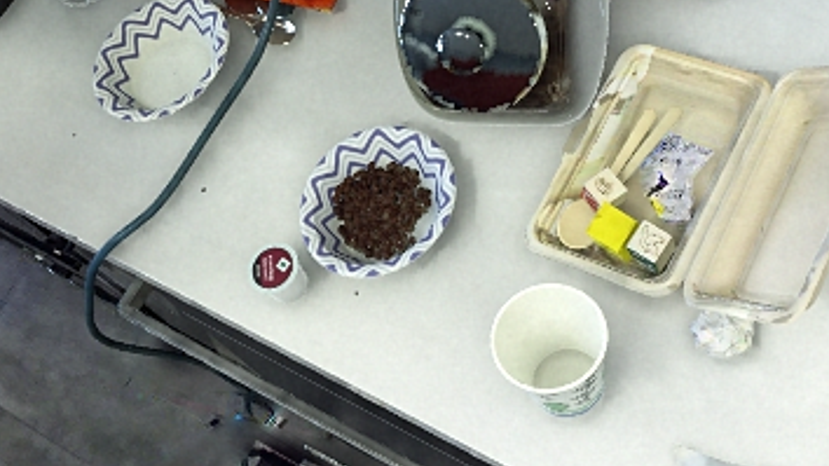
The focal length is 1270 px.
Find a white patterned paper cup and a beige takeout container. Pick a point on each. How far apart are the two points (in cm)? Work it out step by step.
White patterned paper cup: at (565, 380), depth ≈ 105.6 cm
Beige takeout container: at (759, 221), depth ≈ 104.1 cm
Difference in the image plane ≈ 20.6 cm
Depth difference = 105.6 - 104.1 = 1.5 cm
Distance = sqrt(difference in the image plane^2 + depth difference^2) = sqrt(20.6^2 + 1.5^2) = 20.7 cm
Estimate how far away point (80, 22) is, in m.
1.40
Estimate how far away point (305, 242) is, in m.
1.16
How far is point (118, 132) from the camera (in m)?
1.32
